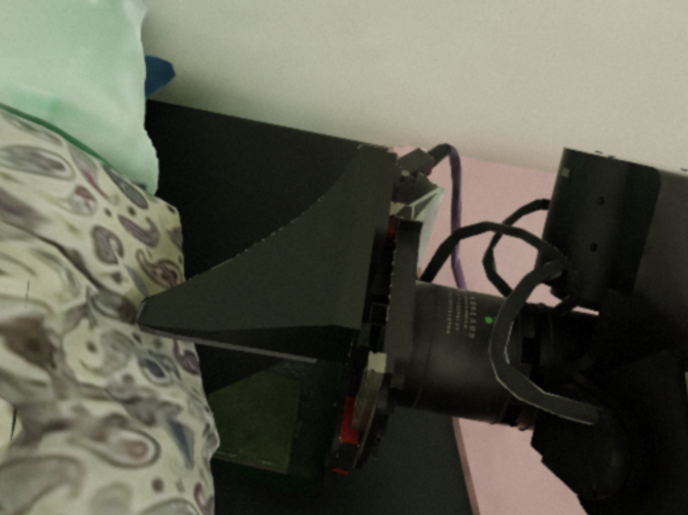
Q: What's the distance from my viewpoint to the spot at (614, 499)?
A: 26.9 cm.
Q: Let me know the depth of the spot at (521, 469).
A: 45.5 cm.
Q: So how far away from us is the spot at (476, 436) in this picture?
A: 46.1 cm.
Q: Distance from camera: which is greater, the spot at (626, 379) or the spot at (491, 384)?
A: The spot at (491, 384).
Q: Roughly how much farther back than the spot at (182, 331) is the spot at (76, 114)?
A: 11.4 cm.
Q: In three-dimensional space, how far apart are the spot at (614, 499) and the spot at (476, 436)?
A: 19.4 cm.
